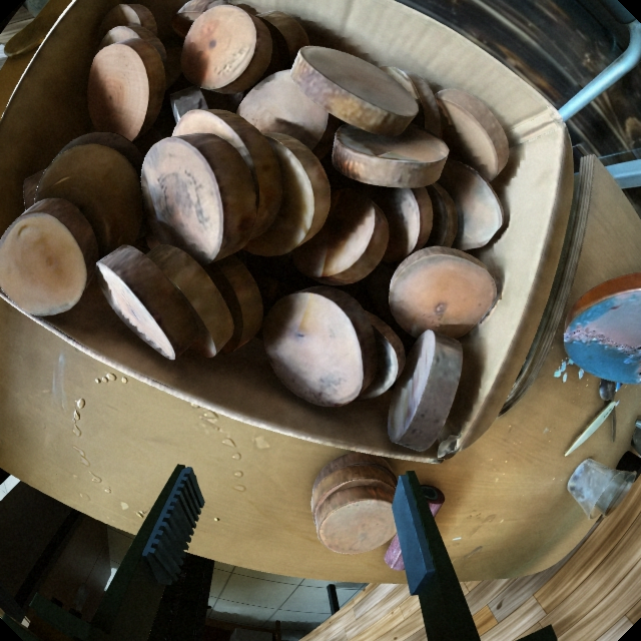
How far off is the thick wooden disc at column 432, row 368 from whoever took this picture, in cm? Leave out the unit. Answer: 15.0
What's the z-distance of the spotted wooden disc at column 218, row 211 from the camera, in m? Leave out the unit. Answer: 0.115
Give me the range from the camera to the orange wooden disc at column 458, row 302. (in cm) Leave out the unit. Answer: 17.2
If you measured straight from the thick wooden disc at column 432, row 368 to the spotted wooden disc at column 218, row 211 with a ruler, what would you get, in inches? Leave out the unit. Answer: 5.0
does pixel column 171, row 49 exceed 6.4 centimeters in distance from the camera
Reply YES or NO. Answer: YES
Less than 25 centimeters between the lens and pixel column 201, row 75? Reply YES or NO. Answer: YES
